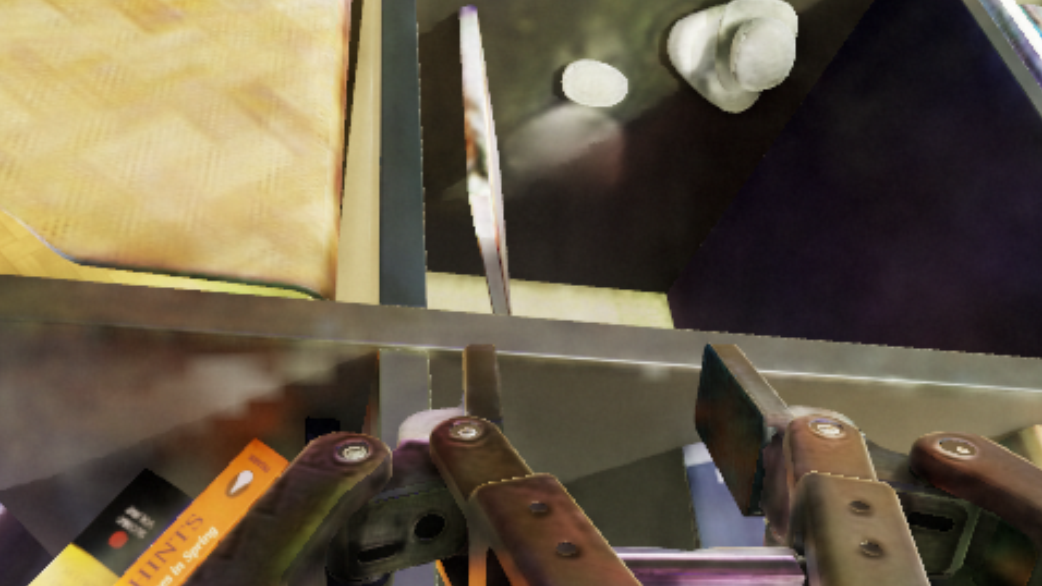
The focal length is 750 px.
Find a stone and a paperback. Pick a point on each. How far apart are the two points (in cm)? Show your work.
Stone: pixel (766, 49), depth ≈ 50.1 cm
Paperback: pixel (498, 258), depth ≈ 46.3 cm
Offset across the image ≈ 23.2 cm
Depth offset = 50.1 − 46.3 = 3.8 cm
Straight-line distance = √(offset across the image² + depth offset²) = √(23.2² + 3.8²) = 23.5 cm
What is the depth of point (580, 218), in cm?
70.0
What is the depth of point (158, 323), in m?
0.218
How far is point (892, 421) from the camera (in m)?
0.299
